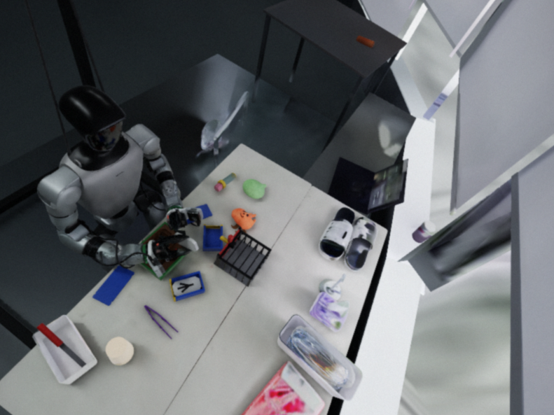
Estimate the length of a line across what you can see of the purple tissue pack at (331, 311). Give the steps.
Actual size ≈ 11.9 cm
Edge pixels: (313, 302), (345, 318)
Size in pixels = √((345 − 313)² + (318 − 302)²) = 36 px
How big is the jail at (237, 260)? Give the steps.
Actual size ≈ 15.4 cm
Edge pixels: (229, 274), (254, 237)
Size in pixels = √((254 − 229)² + (274 − 237)²) = 45 px
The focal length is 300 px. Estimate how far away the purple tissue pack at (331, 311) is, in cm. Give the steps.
Depth = focal length × actual size / size in pixels = 300 × 11.9 / 36 = 99.2 cm
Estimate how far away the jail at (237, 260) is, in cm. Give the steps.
Depth = focal length × actual size / size in pixels = 300 × 15.4 / 45 = 102.7 cm
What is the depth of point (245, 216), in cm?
117.3
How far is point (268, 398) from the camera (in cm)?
85.7
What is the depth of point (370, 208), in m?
1.576
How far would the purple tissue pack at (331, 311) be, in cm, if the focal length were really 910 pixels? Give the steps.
Depth = focal length × actual size / size in pixels = 910 × 11.9 / 36 = 300.8 cm
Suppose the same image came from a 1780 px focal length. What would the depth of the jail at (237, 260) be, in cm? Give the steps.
Depth = focal length × actual size / size in pixels = 1780 × 15.4 / 45 = 609.2 cm
